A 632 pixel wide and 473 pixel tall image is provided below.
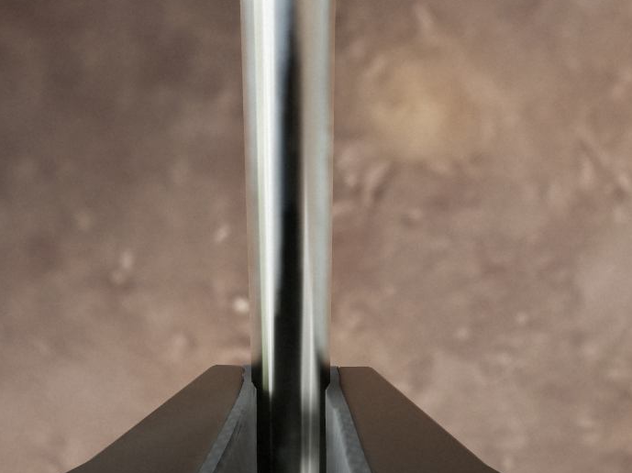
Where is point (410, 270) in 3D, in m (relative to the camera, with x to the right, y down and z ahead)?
(0.021, 0.008, 0.181)

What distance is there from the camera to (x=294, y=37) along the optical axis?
61mm

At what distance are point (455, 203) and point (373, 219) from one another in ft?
0.059

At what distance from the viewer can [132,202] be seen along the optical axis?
0.170 m

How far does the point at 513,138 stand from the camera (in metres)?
0.172

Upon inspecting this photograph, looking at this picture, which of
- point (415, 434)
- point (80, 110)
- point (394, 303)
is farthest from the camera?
point (394, 303)

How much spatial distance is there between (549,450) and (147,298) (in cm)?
10.5

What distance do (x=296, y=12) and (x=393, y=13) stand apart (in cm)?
10.6

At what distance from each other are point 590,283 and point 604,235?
0.47 inches

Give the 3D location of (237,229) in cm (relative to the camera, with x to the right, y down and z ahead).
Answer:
(-1.7, -0.1, 17.4)

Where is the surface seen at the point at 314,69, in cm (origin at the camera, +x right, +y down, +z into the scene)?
(0.0, -1.3, 6.2)

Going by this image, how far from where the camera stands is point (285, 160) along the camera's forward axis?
65 mm

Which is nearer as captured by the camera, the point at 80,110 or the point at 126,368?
the point at 80,110

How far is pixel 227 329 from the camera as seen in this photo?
18.3 centimetres

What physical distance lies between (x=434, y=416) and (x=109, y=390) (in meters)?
0.076

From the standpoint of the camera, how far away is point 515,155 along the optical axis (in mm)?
173

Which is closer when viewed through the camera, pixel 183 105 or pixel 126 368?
pixel 183 105

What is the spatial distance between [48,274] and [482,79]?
10.0 cm

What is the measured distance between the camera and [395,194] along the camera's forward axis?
175 millimetres

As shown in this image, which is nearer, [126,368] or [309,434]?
[309,434]

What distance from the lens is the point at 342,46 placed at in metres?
0.162

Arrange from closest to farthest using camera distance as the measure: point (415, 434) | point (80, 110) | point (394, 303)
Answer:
1. point (415, 434)
2. point (80, 110)
3. point (394, 303)

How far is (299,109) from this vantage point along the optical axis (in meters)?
0.063
